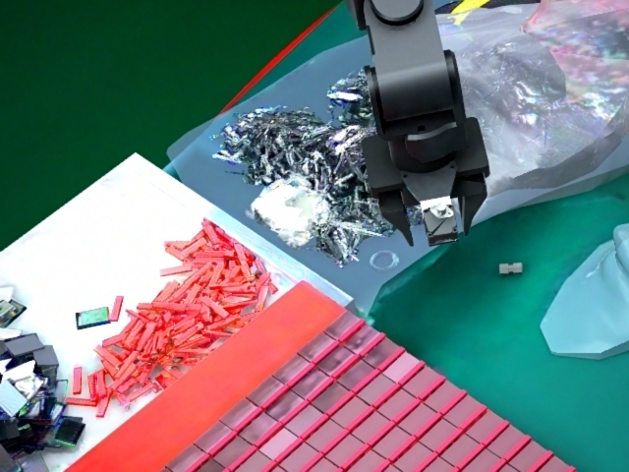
The estimated depth of the surface at 220,279 from the camera is 1.98 m.
The distance between the lens and the surface at 484,251 is 1.99 m.
The camera sees the surface at 142,253 at a depth of 2.03 m.
